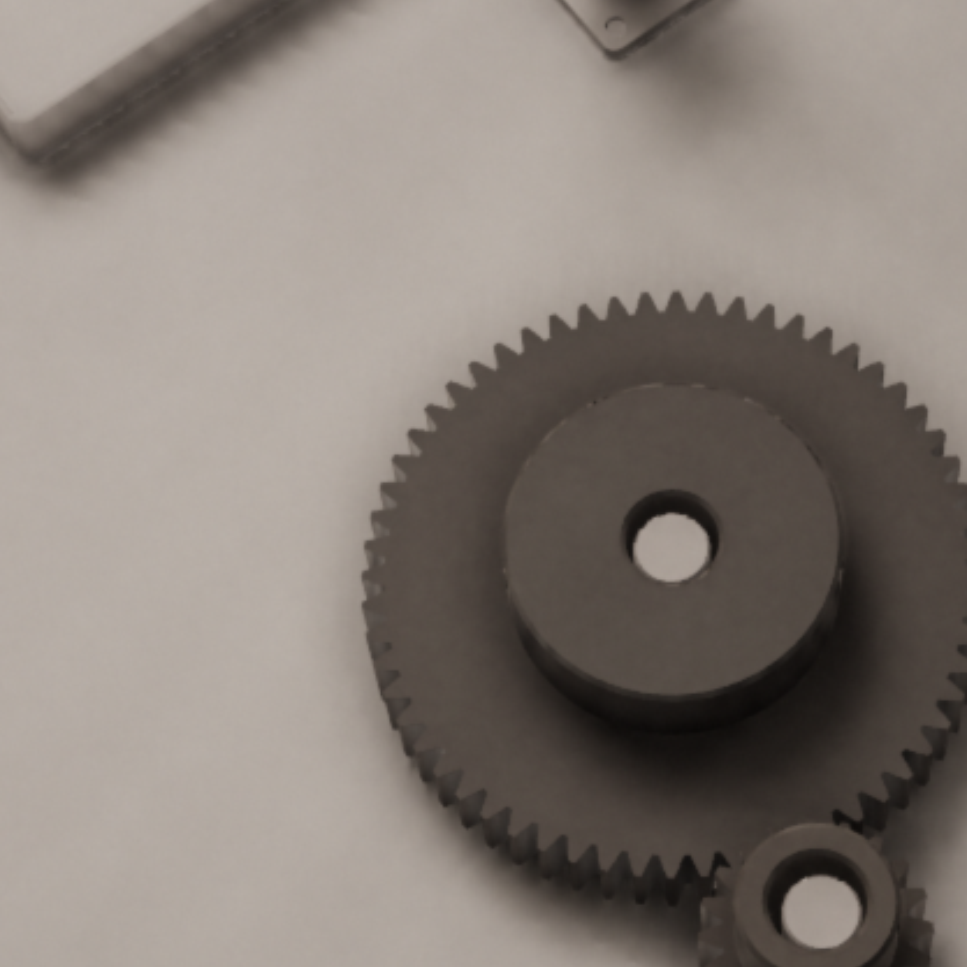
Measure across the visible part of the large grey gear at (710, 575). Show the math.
Physical size: about 6.2 cm
Edge pixels: (384, 702), (957, 479)
Apparent size = sqrt((957 - 384)^2 + (702 - 479)^2) = 615 px
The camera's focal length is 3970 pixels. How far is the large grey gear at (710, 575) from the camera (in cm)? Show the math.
Depth = focal length * physical size / apparent size = 3970 * 6.2 / 615 = 40.0 cm
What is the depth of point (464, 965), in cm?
39.4
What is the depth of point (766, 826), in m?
0.387
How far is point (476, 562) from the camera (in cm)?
39.9
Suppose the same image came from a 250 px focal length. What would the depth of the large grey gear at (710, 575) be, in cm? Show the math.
Depth = focal length * physical size / apparent size = 250 * 6.2 / 615 = 2.5 cm
